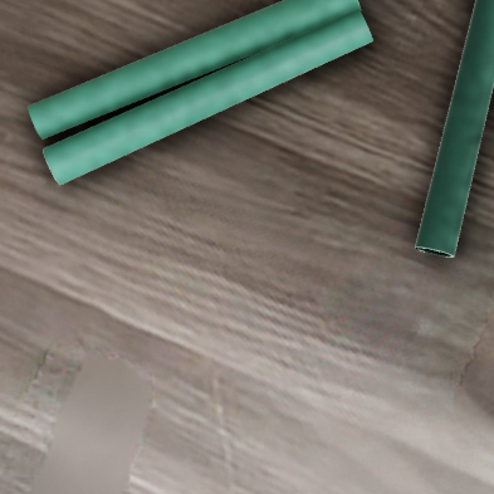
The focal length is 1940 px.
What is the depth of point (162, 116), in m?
1.009
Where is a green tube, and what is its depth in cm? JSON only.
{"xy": [454, 189], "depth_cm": 100.3}
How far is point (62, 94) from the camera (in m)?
1.013
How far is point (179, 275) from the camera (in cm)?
101.3
